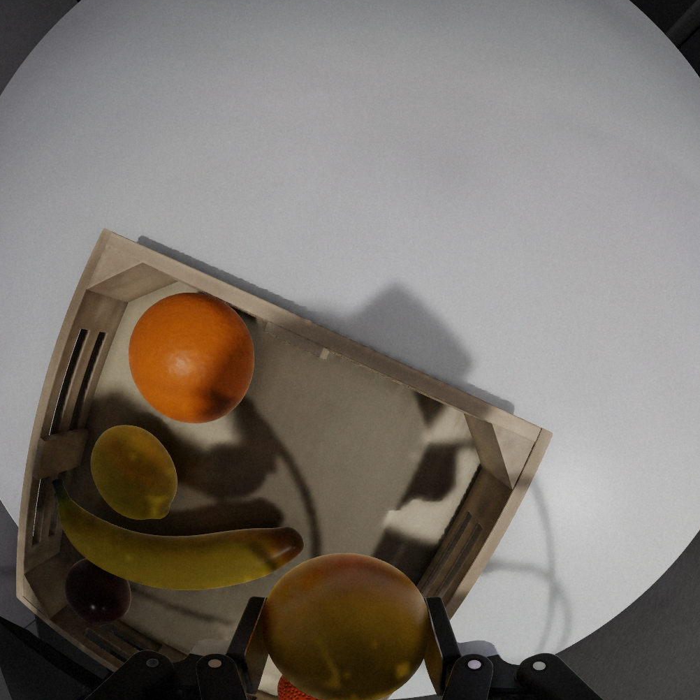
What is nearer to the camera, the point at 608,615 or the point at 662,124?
the point at 608,615

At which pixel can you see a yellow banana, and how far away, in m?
(92,534), 0.183 m

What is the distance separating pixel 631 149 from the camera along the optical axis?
241 millimetres

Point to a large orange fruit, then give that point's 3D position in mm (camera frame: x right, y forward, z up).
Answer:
(170,360), at (-83, 157, -5)

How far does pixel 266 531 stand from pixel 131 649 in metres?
0.18

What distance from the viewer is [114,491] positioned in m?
0.17

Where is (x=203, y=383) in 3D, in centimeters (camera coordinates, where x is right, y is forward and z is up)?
(-6.8, 16.5, -1.6)

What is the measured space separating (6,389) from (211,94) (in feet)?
1.01

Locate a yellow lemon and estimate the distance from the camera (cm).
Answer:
(129, 450), 17.9 cm

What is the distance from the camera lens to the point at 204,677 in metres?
0.07

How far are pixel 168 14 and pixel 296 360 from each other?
1.307 ft

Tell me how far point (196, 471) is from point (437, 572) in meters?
0.17

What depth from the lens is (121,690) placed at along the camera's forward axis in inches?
2.14

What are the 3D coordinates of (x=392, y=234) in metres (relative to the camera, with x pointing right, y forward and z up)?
(0.028, 0.234, 0.075)

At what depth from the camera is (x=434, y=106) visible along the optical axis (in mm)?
240

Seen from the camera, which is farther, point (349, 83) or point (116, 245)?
point (349, 83)

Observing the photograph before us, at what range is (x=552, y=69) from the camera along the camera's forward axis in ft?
0.80

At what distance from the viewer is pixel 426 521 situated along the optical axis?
0.724ft

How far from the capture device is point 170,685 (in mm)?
66

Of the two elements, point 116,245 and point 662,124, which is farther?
point 662,124
